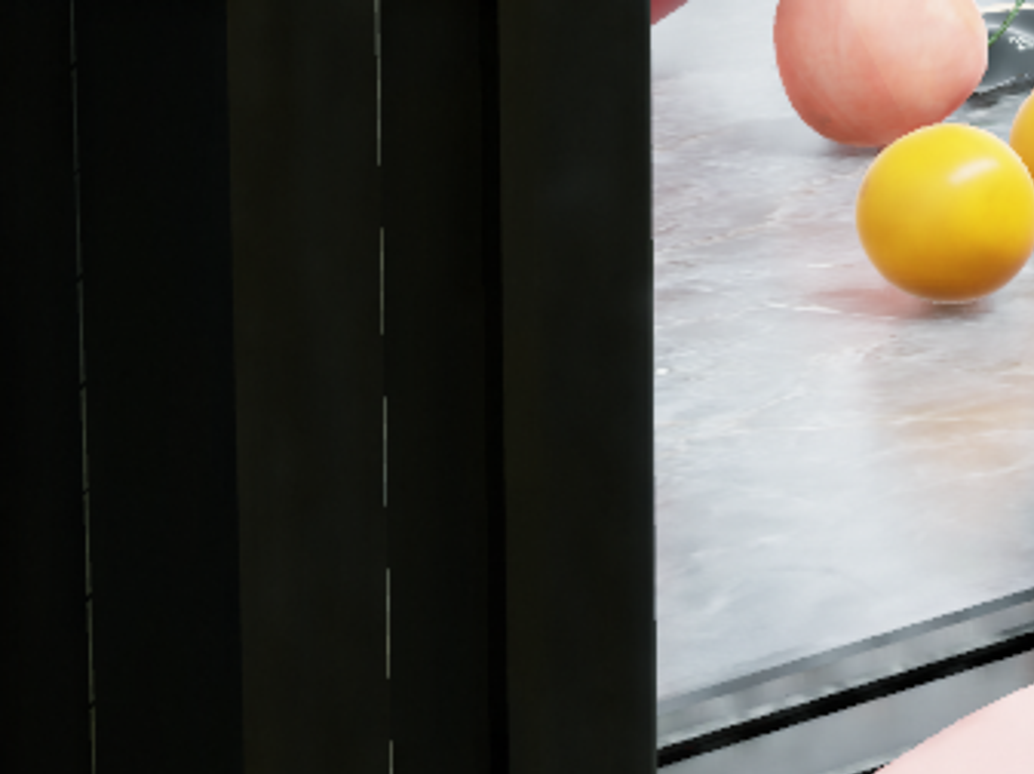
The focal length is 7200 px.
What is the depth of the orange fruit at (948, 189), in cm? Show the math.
Actual size ~ 3.3 cm
Edges: (948, 122), (948, 304)
Size in the image = 304 - 122 = 182 px
Distance from the camera = focal length * actual size / size in the image = 7200 * 3.3 / 182 = 130.5 cm
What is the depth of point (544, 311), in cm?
45.5
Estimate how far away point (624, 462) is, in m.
0.464
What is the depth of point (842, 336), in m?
1.280
